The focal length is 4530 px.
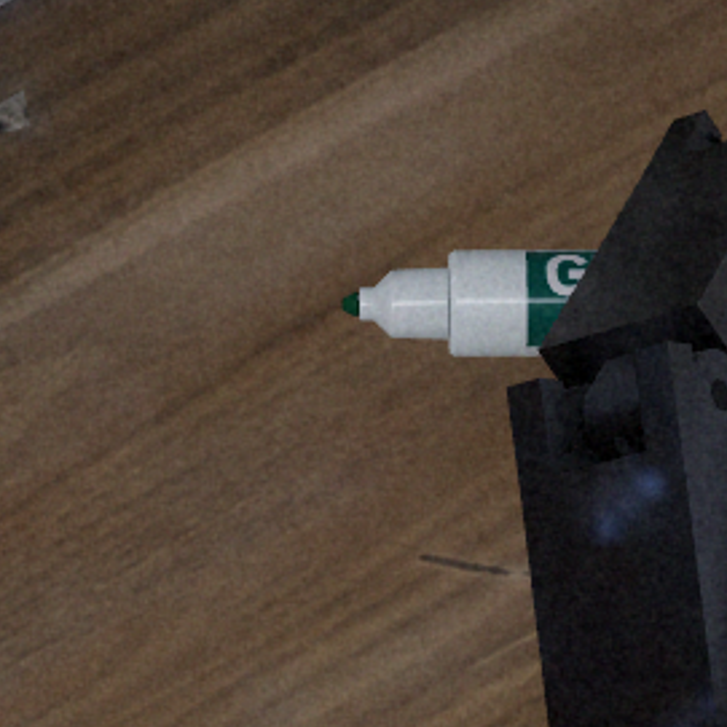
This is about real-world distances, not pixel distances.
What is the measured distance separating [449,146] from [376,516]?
0.321 feet

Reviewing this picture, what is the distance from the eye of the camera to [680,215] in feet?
2.33

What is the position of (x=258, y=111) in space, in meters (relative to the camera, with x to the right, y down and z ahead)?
(-0.026, -0.063, 1.133)

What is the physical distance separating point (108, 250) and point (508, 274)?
363mm

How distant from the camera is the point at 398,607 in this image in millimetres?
1090

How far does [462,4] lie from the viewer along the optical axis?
44.91 inches

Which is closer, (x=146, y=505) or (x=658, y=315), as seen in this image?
(x=658, y=315)

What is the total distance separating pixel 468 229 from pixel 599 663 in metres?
0.45

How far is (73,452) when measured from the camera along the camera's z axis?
110.6 centimetres

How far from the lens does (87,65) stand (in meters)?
1.14

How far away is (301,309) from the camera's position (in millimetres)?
1116

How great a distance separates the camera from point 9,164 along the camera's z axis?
3.710 feet

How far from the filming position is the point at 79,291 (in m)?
1.12

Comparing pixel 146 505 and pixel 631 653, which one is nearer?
pixel 631 653

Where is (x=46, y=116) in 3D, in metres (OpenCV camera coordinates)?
(-0.079, -0.062, 1.135)

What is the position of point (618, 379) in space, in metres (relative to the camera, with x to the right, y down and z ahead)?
(0.039, 0.002, 0.687)

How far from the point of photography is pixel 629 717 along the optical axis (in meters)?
0.67

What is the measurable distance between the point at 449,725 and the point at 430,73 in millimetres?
168

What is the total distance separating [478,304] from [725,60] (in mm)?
376

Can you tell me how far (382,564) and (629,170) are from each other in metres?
0.12
